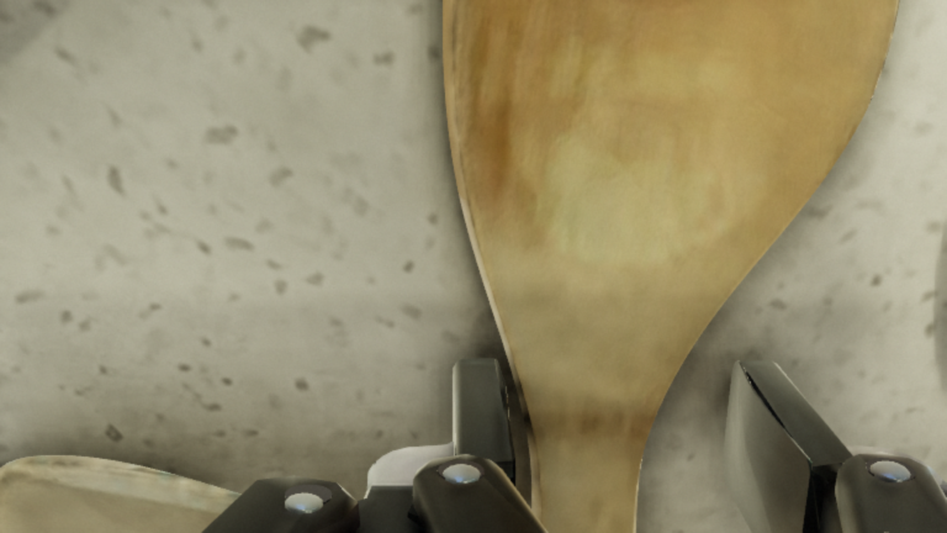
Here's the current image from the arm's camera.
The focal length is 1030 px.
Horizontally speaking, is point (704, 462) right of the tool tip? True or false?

true

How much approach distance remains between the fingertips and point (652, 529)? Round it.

about 0.01 m

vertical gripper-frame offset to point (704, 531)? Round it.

down by 0.03 m

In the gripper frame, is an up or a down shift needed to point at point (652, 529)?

down

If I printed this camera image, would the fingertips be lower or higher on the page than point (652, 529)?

higher

